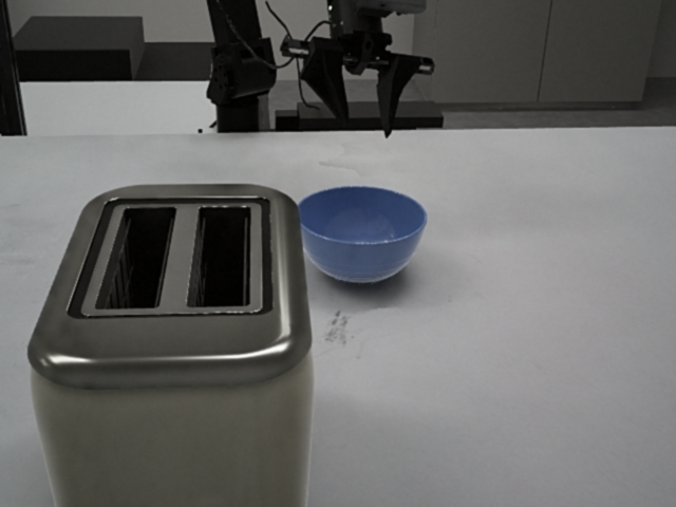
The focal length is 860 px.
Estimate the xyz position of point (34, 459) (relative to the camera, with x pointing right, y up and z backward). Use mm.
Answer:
(-218, -148, -618)

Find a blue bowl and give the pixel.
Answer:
[357, 227]

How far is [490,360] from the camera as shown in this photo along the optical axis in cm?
73.9

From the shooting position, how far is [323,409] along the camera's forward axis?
67.6 cm

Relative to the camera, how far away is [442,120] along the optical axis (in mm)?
1229

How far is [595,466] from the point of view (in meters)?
0.627

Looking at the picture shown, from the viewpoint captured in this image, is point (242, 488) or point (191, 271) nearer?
point (242, 488)

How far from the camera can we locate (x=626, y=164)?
44.70 inches

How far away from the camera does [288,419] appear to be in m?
0.446

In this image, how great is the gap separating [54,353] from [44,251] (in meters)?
0.490

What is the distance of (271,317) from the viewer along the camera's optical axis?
1.500 feet

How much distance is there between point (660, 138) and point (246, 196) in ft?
2.716

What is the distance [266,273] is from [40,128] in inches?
37.49

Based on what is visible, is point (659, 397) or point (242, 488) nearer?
point (242, 488)

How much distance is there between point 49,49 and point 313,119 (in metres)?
0.656

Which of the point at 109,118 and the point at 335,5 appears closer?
the point at 335,5

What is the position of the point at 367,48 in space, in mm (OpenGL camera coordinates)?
(30, 213, -896)

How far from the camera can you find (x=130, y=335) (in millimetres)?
439
